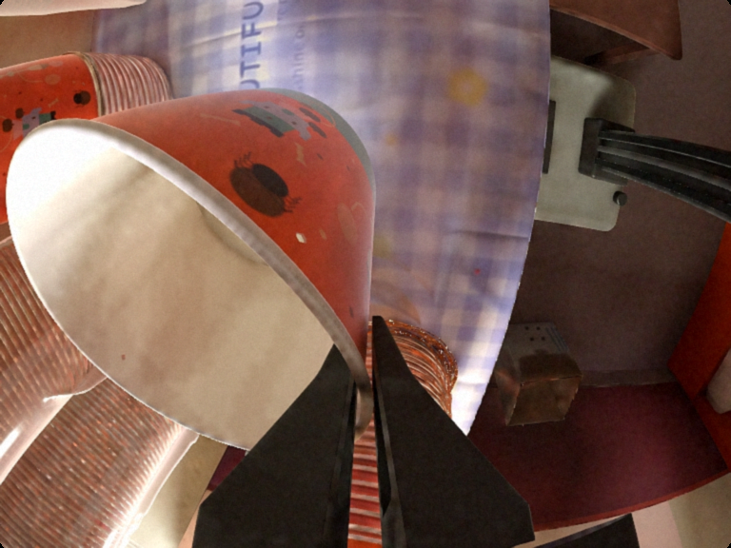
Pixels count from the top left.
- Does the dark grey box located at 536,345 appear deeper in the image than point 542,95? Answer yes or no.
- Yes.
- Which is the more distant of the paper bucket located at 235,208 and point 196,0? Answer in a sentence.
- Point 196,0 is the more distant one.
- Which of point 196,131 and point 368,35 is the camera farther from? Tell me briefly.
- Looks like point 368,35.
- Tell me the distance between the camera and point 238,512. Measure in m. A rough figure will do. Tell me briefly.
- 0.03 m, roughly.
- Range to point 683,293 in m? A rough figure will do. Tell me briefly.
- Somewhere near 0.93 m.
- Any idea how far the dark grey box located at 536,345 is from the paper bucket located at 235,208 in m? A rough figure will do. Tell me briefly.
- Around 1.19 m.
